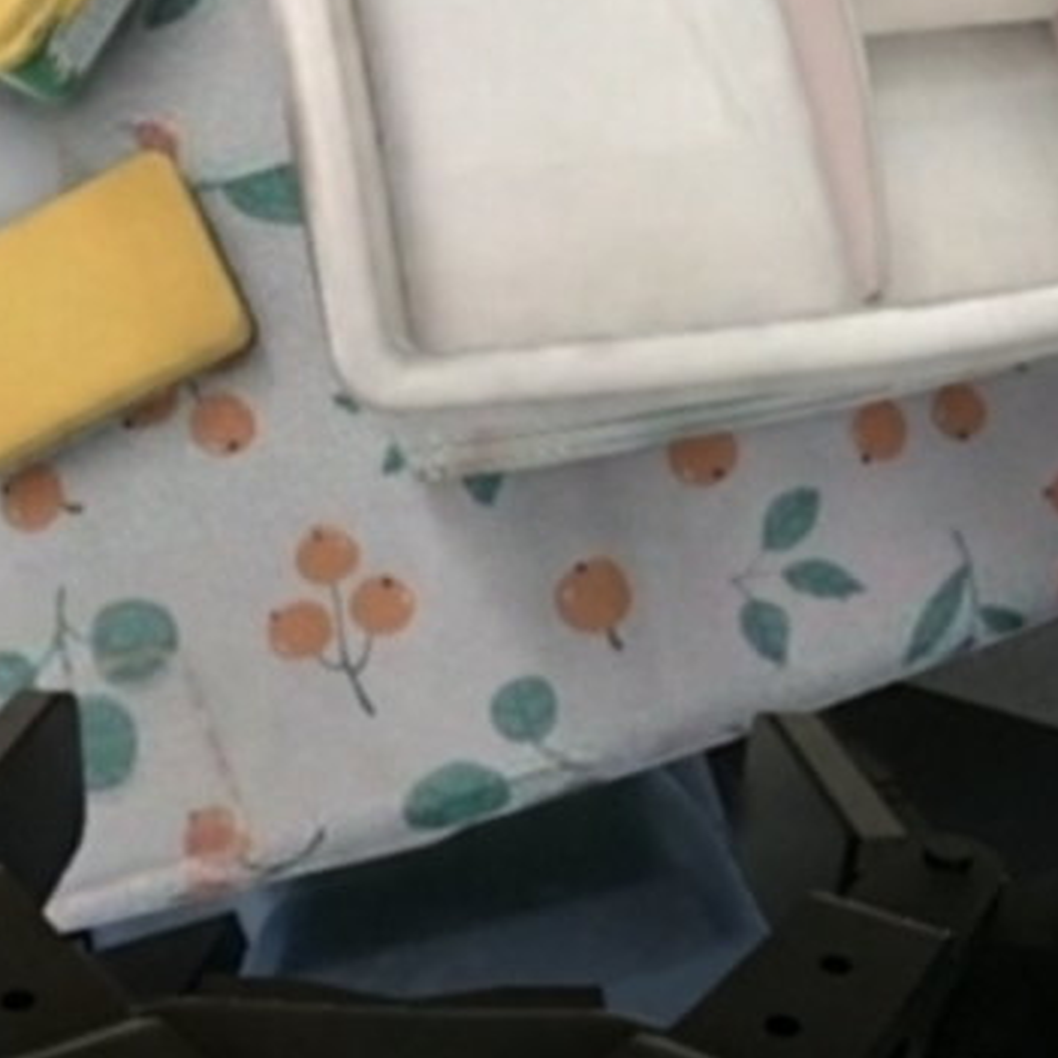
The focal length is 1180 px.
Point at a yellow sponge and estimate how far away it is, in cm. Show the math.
Location: (73, 339)
Opposite edges: (18, 220), (119, 415)
Size in pixels = sqrt((119 - 18)**2 + (415 - 220)**2) = 220 px
Real size ~ 7.6 cm
Depth = focal length * real size / size in pixels = 1180 * 7.6 / 220 = 40.8 cm
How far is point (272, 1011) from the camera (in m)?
0.08
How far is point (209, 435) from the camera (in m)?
0.40
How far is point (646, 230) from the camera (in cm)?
20.0
